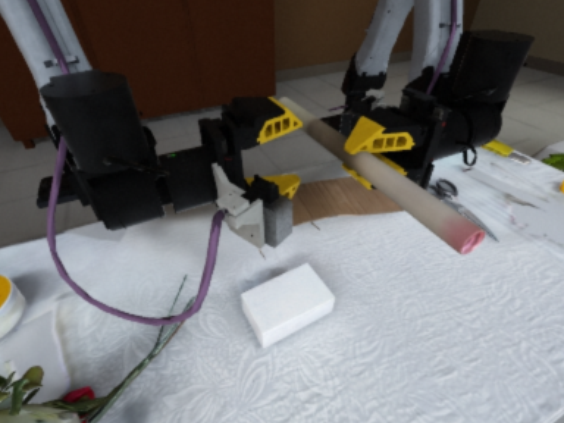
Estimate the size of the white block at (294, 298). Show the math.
Physical size ≈ 10.1 cm
Endpoints: (249, 322), (324, 284)
Size in the image = √((324 - 249)² + (322 - 284)²) = 84 px
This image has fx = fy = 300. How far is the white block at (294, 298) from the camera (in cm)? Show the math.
Depth = focal length · physical size / size in the image = 300 · 10.1 / 84 = 36.1 cm
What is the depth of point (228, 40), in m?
1.710
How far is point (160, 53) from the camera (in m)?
1.610
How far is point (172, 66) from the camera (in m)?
1.670
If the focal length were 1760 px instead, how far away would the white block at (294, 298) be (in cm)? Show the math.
Depth = focal length · physical size / size in the image = 1760 · 10.1 / 84 = 211.6 cm
